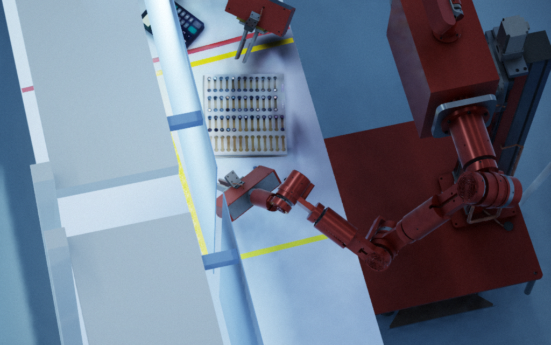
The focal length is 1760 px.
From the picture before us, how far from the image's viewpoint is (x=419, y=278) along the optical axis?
4.913 metres

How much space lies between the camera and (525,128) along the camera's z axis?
15.135 ft

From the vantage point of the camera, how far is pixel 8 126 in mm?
5368

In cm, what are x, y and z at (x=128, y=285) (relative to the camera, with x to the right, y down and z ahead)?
(-24.1, 18.5, 288.7)

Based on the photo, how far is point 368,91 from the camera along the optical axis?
548.0 cm

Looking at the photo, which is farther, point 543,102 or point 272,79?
point 543,102

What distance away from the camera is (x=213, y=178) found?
3.055 meters

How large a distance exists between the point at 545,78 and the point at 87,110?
1.686 metres

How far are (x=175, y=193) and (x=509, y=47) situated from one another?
92.1 centimetres

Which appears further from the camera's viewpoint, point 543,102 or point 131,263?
point 543,102

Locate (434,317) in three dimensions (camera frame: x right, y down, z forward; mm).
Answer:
(453, 414, 5007)

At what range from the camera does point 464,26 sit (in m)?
4.139

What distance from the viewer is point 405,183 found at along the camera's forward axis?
5.046 m

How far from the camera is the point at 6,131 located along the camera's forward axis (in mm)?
5359

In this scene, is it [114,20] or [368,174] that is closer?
[114,20]

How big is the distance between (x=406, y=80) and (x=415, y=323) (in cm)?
98.9

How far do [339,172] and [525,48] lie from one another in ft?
3.004
